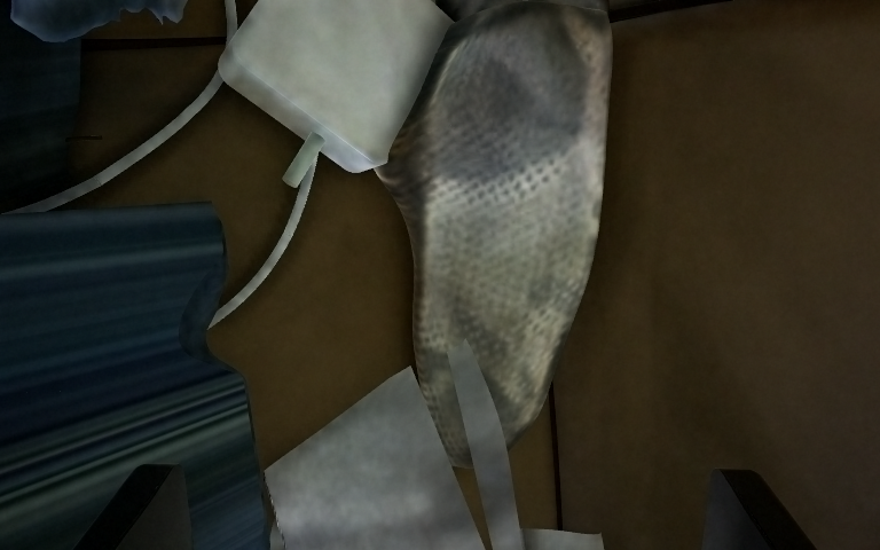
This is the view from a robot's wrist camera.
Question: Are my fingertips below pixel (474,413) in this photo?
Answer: Yes.

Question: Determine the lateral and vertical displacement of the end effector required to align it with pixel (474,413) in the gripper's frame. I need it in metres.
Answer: Right: 0.012 m, then down: 0.046 m.

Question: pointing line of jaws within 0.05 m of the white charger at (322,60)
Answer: No.

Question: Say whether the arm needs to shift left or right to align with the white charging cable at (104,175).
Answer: Left.

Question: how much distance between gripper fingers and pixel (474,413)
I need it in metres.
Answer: 0.119 m.

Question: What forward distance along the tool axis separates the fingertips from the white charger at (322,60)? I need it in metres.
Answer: 0.145 m.

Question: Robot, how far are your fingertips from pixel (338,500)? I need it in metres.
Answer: 0.143 m.

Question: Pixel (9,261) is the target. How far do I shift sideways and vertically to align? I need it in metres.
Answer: Left: 0.102 m, then up: 0.031 m.

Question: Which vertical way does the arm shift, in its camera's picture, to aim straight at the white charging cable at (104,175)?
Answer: Up.

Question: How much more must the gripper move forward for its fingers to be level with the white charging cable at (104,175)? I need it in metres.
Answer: 0.129 m.

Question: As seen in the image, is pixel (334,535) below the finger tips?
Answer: Yes.

